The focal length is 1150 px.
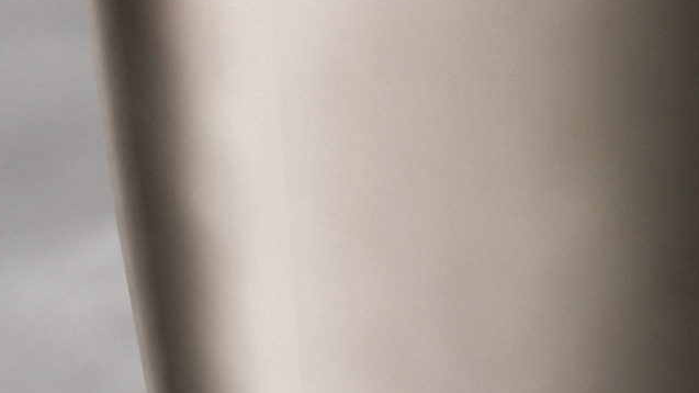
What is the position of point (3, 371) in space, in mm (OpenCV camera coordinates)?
(-33, 17, 112)

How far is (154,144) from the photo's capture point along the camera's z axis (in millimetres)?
55

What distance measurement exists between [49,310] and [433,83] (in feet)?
0.251

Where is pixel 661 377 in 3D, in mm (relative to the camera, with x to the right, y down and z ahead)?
(15, 8, 53)

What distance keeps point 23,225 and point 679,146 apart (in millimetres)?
75

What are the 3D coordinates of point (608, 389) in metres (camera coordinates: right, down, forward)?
(0.012, 0.009, 0.053)

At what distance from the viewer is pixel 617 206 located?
0.161ft

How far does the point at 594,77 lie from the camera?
0.046 metres

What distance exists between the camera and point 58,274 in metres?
0.113

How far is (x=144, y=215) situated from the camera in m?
0.059

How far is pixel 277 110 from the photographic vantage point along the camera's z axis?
0.049m

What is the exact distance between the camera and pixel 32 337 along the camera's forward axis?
113 mm

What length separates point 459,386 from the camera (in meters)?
0.052

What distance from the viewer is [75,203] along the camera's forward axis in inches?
4.41

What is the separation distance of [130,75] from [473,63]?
0.018 meters

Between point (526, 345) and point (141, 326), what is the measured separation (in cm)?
2.6
